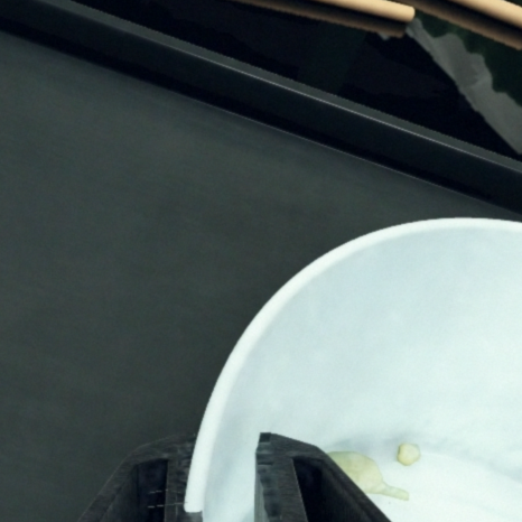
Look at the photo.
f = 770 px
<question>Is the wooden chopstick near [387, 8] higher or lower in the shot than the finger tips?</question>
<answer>Higher</answer>
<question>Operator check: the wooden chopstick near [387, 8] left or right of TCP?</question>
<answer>Right</answer>
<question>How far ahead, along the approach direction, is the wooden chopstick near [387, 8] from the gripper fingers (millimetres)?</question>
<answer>212 mm</answer>
